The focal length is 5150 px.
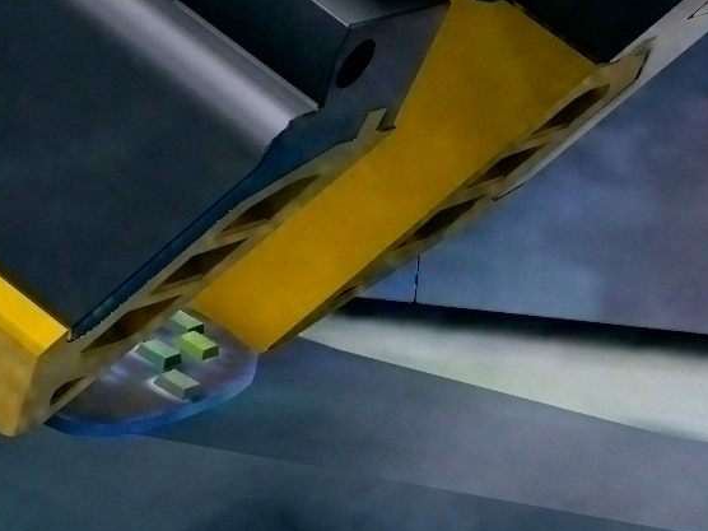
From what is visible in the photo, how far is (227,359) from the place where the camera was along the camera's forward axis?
0.59m

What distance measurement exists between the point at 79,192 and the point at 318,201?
0.07 metres

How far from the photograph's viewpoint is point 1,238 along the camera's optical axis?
52.6cm

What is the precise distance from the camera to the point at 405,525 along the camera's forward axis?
622mm

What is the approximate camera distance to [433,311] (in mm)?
673

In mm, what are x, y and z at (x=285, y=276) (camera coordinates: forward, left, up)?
(593, 8, -1)

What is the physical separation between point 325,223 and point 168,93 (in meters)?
0.08

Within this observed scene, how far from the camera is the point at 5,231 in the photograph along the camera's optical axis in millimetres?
526

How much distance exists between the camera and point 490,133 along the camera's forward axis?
574mm

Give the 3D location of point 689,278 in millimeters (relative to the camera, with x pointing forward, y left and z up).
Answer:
(661, -43, -2)

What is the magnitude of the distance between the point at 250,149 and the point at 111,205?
19 mm

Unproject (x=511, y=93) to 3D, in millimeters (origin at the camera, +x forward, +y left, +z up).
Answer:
(572, -17, 19)

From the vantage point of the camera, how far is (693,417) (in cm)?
65.2

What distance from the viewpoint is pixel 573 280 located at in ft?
2.17

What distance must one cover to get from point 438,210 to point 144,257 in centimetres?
7.4

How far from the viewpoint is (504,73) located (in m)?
0.57

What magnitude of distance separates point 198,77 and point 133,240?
19 millimetres
